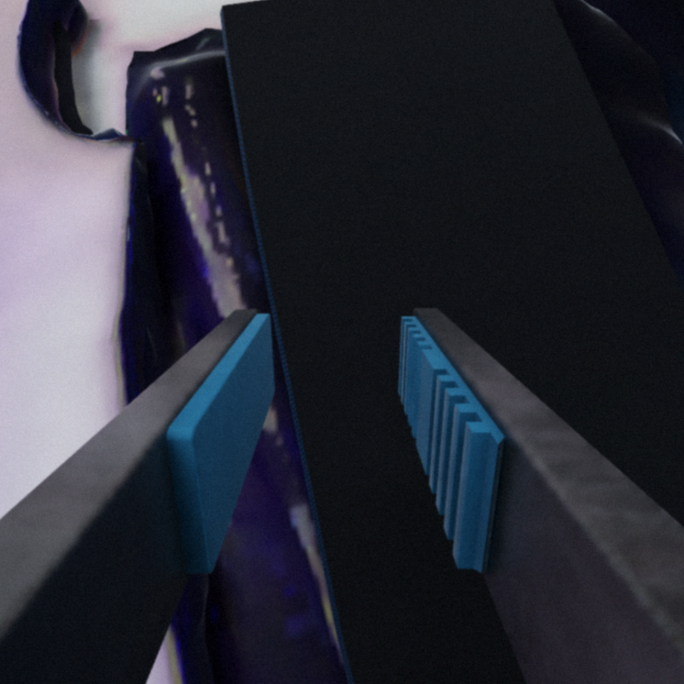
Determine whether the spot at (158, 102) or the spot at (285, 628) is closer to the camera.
the spot at (285, 628)
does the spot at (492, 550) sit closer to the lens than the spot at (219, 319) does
yes
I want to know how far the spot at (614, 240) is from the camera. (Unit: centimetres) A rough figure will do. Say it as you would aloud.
nineteen centimetres
